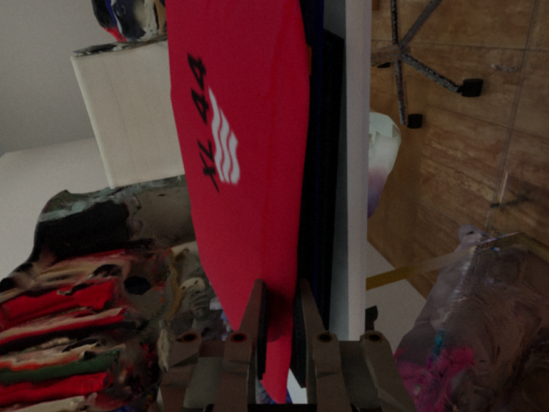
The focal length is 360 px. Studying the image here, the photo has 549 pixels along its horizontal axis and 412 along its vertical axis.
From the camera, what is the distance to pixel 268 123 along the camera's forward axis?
13.9 centimetres

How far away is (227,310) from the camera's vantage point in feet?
1.095

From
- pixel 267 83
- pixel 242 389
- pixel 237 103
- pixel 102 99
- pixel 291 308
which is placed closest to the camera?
pixel 242 389

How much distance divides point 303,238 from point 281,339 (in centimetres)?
6.5

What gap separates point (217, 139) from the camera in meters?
0.192

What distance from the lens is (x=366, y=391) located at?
0.131m

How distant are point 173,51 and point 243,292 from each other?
161mm

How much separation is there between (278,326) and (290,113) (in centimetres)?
11.4

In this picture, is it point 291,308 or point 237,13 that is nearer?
point 237,13

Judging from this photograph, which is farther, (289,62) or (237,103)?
(237,103)

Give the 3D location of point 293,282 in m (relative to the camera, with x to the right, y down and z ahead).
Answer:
(0.009, 0.036, 0.168)

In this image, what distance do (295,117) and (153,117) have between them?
1203 mm

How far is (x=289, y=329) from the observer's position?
7.66 inches

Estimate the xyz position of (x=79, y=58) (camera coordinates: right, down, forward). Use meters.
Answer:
(-0.644, -0.486, 1.200)

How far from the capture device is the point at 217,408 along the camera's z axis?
0.328ft

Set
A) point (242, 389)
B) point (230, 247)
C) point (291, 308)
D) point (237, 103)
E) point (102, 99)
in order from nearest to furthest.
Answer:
1. point (242, 389)
2. point (237, 103)
3. point (291, 308)
4. point (230, 247)
5. point (102, 99)

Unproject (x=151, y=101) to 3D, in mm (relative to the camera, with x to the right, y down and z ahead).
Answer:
(-413, -352, 1215)

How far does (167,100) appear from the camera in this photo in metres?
1.219

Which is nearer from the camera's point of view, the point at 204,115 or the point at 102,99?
the point at 204,115

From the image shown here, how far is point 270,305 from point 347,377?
0.060 metres

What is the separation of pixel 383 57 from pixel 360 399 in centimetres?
113.5

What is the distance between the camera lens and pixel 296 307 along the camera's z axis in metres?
0.166

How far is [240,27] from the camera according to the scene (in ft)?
0.454
